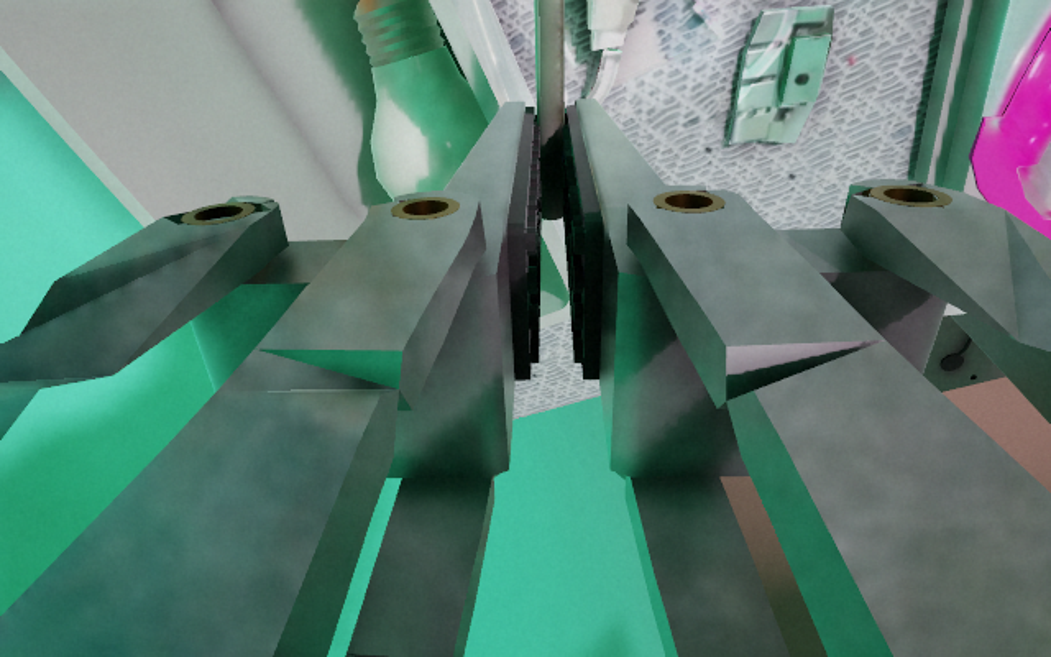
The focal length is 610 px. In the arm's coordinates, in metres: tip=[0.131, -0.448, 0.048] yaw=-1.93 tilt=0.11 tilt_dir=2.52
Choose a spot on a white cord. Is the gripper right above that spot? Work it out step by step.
White cord: at (606, 68)
Going straight down, the gripper lands at: (556, 48)
Gap right in the picture: about 0.018 m
Gap up in the picture: about -0.005 m
Picture right, in the arm's axes = (cos(yaw), sin(yaw)) = (cos(-1.93), sin(-1.93)) = (-0.352, -0.936)
Picture up, in the arm's axes = (-sin(yaw), cos(yaw)) = (0.936, -0.352)
Move = gap right * picture right + gap up * picture up = 0.018 * (-0.352, -0.936) + (-0.005) * (0.936, -0.352) = (-0.011, -0.015) m
New position = tip + move = (0.131, -0.448) + (-0.011, -0.015) = (0.120, -0.463) m
Distance to move = sqrt((-0.011)^2 + (-0.015)^2) = 0.019 m
Lined up (within 0.02 m)? 0.019 < 0.02, so yes
